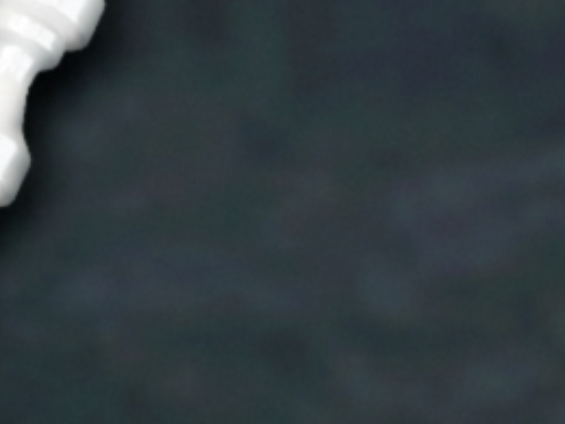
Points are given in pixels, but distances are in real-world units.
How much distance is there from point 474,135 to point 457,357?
2.1 centimetres

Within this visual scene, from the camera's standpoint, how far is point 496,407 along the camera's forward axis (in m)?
0.484

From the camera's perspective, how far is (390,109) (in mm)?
493

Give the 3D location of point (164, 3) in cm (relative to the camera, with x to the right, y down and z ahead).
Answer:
(-1.1, -1.9, 49.6)

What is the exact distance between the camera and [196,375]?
1.589 feet

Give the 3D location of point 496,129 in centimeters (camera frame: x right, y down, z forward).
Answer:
(1.9, -0.7, 49.2)

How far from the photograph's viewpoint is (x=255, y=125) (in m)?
0.492

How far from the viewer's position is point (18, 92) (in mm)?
485

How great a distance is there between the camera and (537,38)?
0.495 m

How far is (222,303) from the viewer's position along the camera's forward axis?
48.7cm

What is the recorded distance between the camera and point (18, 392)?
19.04 inches

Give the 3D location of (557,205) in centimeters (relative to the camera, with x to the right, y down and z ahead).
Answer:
(2.4, -0.1, 49.0)

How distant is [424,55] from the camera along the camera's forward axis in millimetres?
495
